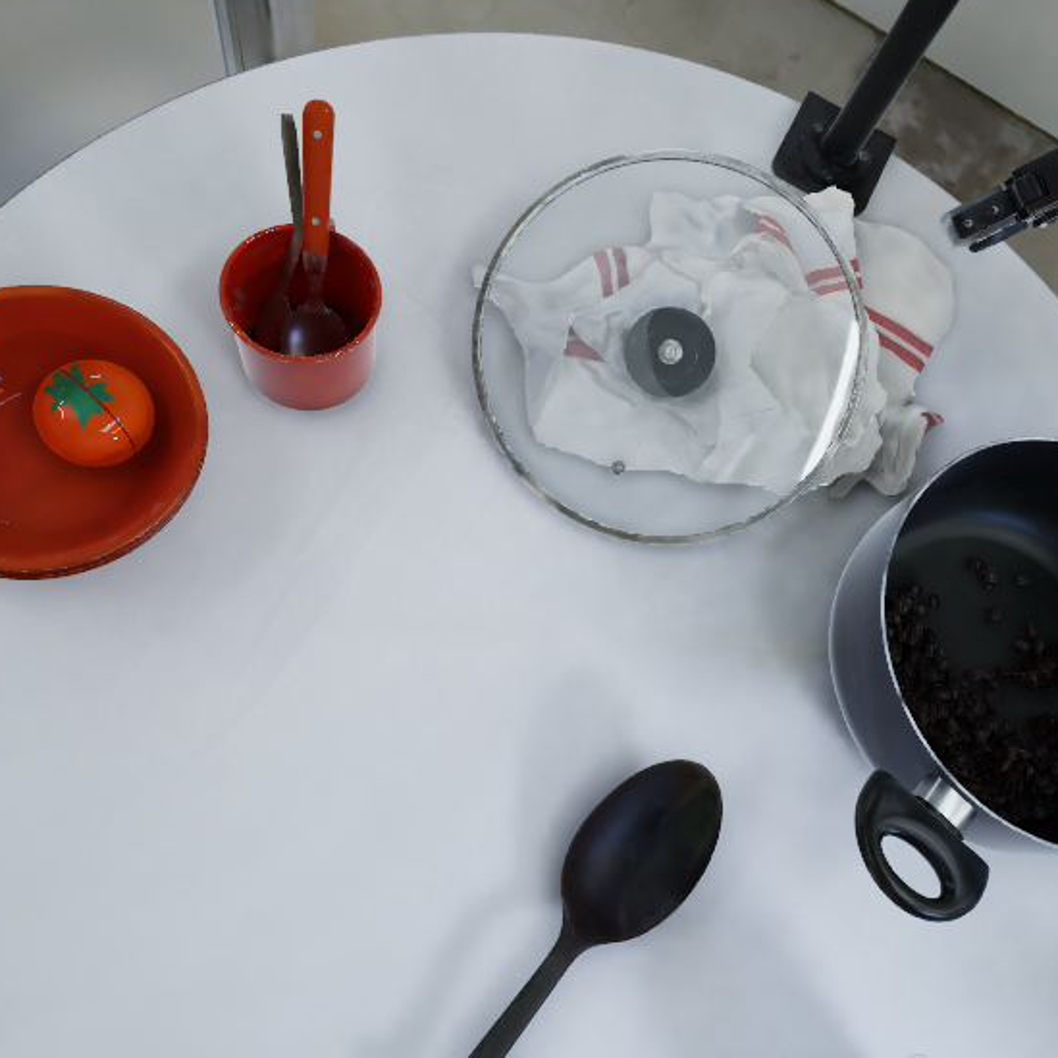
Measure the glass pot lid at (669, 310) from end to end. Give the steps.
Real size ≈ 25.0 cm
Opposite edges: (669, 148), (669, 544)
Size in pixels = 544 - 148 = 396 px
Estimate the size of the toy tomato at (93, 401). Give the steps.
Real size ≈ 5.8 cm
Opposite edges: (93, 360), (93, 466)
Size in pixels = 466 - 360 = 106 px
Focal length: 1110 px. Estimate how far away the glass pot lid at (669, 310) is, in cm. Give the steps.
Depth = focal length · real size / size in pixels = 1110 · 25.0 / 396 = 70.1 cm
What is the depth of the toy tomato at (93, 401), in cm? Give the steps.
Depth = focal length · real size / size in pixels = 1110 · 5.8 / 106 = 60.7 cm
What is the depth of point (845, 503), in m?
0.756
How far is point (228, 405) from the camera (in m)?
0.676
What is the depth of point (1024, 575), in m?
0.762
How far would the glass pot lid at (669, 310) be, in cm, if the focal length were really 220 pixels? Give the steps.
Depth = focal length · real size / size in pixels = 220 · 25.0 / 396 = 13.9 cm
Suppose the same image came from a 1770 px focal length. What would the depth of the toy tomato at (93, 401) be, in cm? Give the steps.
Depth = focal length · real size / size in pixels = 1770 · 5.8 / 106 = 96.8 cm
